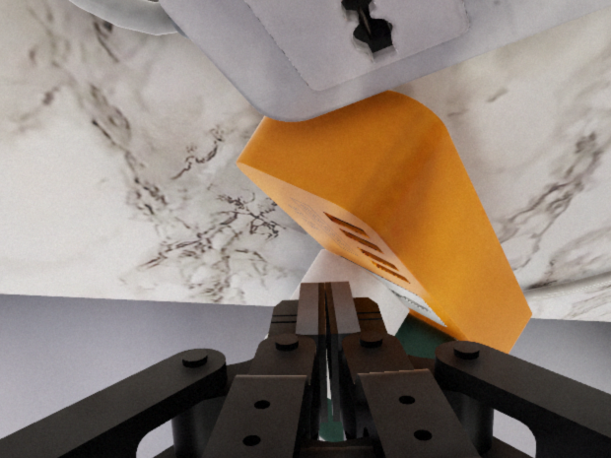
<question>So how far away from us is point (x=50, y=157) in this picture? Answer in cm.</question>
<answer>Roughly 18.9 centimetres.</answer>
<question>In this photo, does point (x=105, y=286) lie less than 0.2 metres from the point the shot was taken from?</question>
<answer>no</answer>
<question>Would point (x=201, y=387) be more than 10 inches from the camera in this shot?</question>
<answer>no</answer>
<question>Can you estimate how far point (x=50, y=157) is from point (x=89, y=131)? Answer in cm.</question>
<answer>Estimated: 2.1 centimetres.</answer>
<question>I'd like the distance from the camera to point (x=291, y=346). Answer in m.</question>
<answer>Depth: 0.113 metres.</answer>
